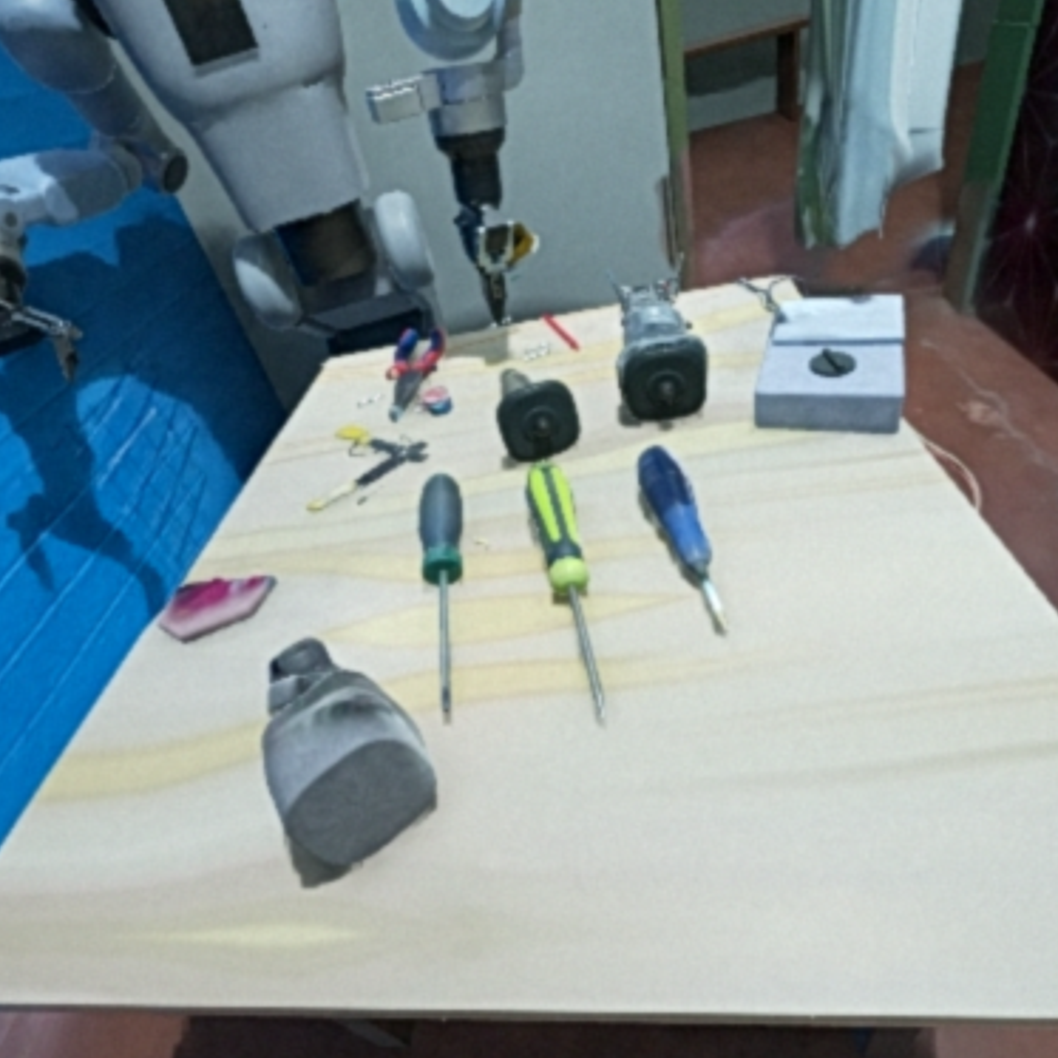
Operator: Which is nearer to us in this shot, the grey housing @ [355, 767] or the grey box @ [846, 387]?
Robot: The grey housing.
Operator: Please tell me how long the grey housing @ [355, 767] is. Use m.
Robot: 0.103 m.
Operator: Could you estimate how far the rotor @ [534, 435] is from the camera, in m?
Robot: 0.536 m.
